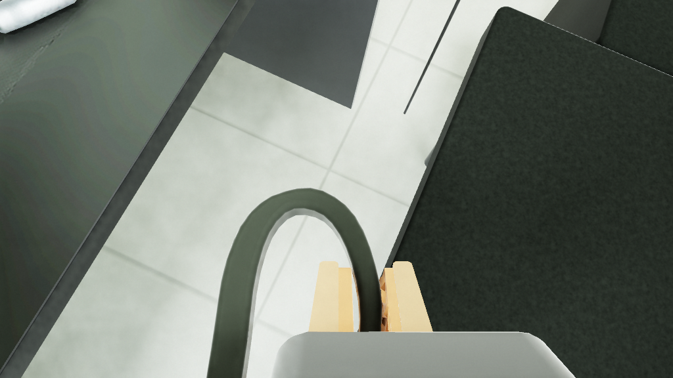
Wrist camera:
Input: how far away is the dark-handled scissors at (267, 223) from the camera in this shot
Answer in centimeters. Round it. Leave out the unit.
Output: 12
Input: Please give distance of the dark-handled scissors at (267, 223) from the point at (117, 362). Answer in centimeters. Round it. Leave out the unit.
Output: 87
Input: which is deeper the point at (652, 5) or the point at (211, 101)
Output: point at (211, 101)
Input: What is the depth separation between the point at (589, 79) and the point at (395, 232), the farther of the two in centimeters? Round it. Leave out the unit.
Output: 35
Input: Which is the more faraway one, the point at (346, 107) or the point at (117, 362)?
Output: point at (346, 107)
Input: Find the real distance, not the image one, between the point at (652, 5) and the point at (589, 79). Answer in centimeters. Round it. Leave out the unit.
Output: 16
